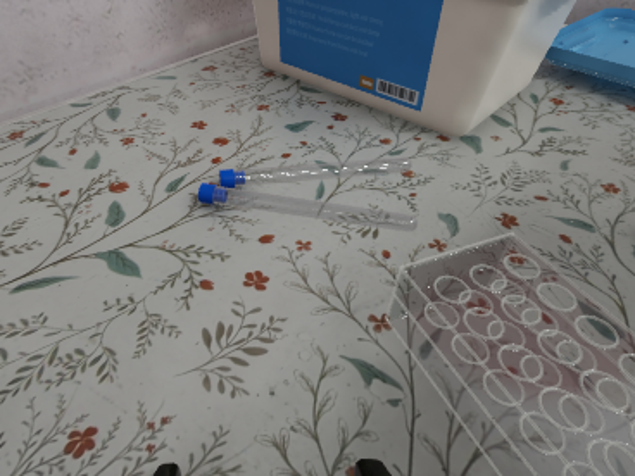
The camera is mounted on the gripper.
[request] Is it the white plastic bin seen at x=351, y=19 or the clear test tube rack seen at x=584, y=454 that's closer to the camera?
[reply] clear test tube rack
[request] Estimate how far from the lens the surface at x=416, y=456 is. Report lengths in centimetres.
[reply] 21.4
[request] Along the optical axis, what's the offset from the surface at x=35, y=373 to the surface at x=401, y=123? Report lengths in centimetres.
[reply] 23.3
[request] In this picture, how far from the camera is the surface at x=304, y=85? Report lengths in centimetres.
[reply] 50.5
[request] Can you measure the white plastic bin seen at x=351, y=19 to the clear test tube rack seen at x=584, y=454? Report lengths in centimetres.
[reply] 38.2
